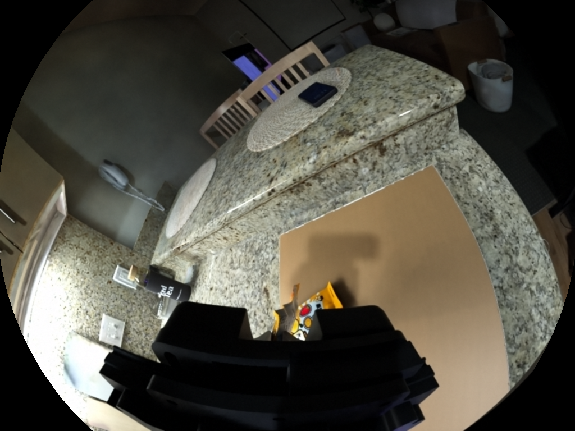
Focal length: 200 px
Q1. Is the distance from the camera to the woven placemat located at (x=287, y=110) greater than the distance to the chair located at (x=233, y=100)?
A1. no

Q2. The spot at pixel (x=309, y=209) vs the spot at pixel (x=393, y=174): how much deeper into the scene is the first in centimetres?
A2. 10.5

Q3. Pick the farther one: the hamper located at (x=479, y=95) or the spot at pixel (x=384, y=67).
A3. hamper located at (x=479, y=95)

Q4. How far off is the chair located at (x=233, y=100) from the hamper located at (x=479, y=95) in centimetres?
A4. 192.9

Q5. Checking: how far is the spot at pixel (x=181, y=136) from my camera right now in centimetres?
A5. 121.8

